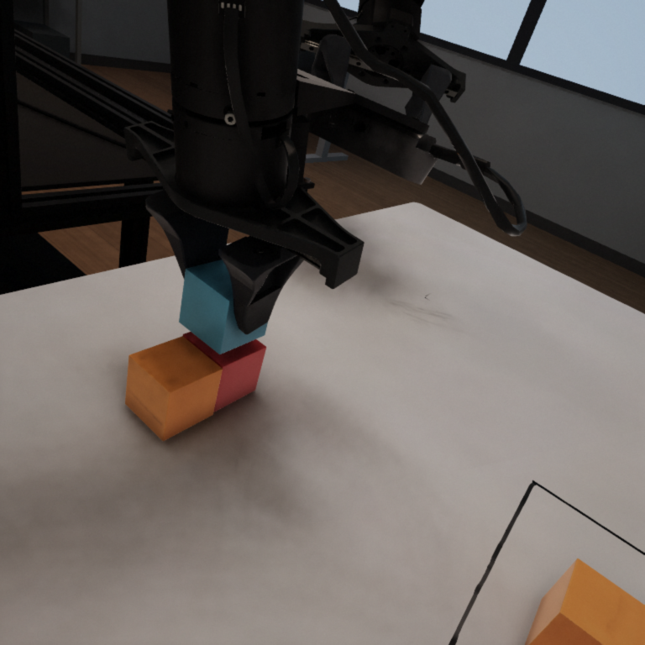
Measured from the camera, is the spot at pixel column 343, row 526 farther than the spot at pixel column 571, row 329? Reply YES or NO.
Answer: NO
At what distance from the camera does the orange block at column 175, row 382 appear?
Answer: 301 mm
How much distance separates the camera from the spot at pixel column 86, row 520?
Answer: 261 mm
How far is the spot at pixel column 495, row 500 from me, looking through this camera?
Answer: 346 mm
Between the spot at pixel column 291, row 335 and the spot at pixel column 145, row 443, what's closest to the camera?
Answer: the spot at pixel column 145, row 443
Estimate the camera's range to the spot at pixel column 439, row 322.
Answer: 537 mm
